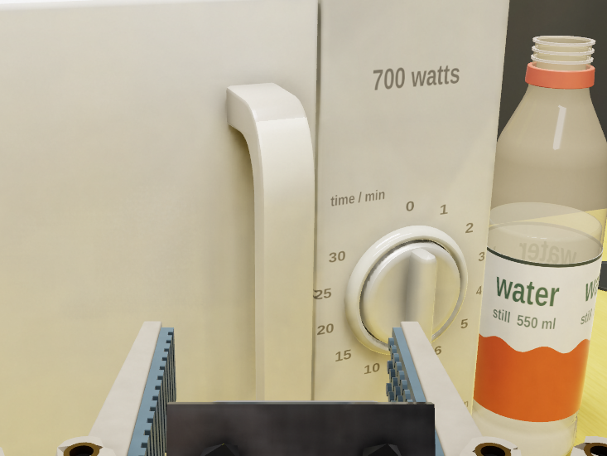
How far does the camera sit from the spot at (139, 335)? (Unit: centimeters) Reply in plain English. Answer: Estimated at 19.9 cm.
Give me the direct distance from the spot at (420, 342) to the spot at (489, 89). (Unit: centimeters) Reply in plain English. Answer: About 15.8 cm apart.
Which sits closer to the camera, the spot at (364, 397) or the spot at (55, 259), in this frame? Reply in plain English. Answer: The spot at (55, 259) is closer.
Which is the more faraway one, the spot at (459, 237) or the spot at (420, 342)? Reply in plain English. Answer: The spot at (459, 237), it's more distant.
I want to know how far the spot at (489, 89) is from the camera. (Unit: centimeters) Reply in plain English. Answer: Estimated at 32.9 cm.
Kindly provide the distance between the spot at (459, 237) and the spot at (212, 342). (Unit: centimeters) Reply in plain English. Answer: The distance is about 10.6 cm.
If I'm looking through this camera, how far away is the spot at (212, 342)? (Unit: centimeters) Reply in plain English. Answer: About 31.5 cm.
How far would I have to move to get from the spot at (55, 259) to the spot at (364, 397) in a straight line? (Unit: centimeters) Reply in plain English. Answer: Around 14.0 cm, point to point.
